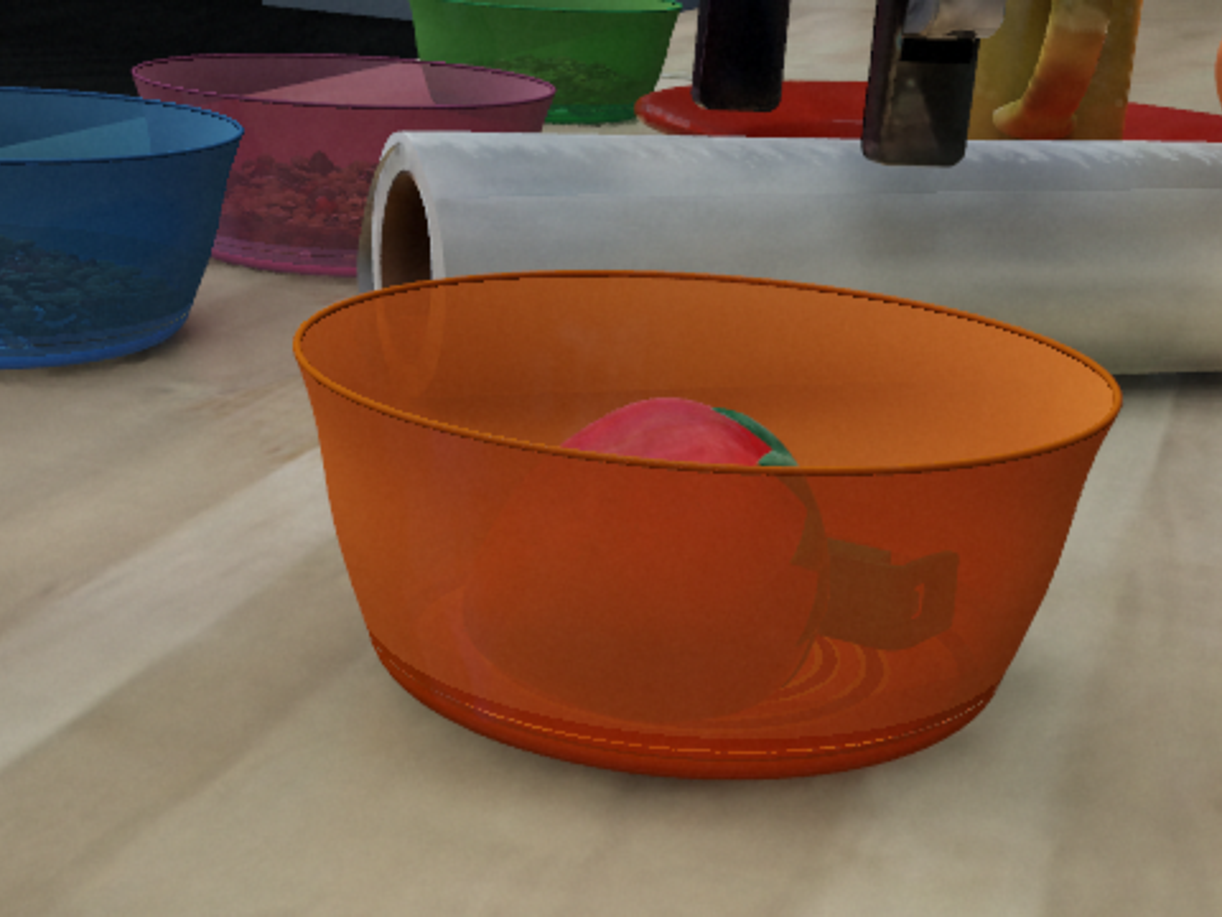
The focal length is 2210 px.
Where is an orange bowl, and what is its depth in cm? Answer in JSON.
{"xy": [971, 444], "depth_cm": 35.7}
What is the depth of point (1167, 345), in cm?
52.3
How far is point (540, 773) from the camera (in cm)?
29.5
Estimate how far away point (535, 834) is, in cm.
27.7
